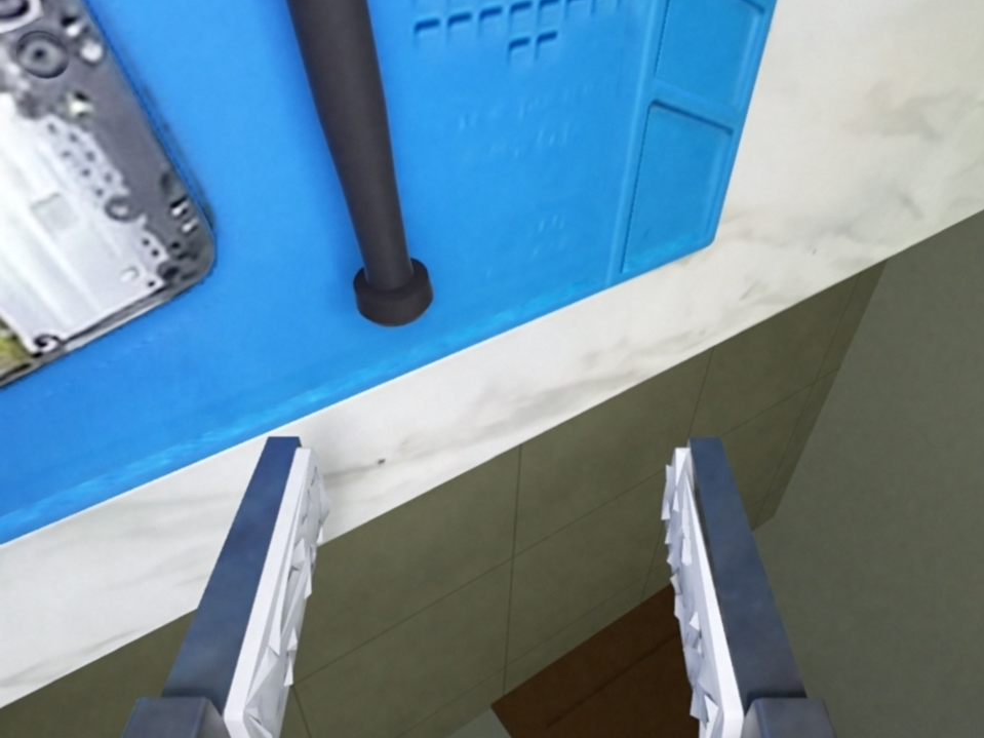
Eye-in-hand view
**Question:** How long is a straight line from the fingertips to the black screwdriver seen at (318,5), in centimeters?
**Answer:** 8.6

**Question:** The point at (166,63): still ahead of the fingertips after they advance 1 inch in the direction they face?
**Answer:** Yes

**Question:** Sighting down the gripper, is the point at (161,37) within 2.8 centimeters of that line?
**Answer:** No

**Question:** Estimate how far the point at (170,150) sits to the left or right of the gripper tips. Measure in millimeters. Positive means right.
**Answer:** -62

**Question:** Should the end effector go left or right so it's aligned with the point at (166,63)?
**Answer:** left

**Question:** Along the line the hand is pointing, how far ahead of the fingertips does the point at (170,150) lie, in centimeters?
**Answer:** 6.2

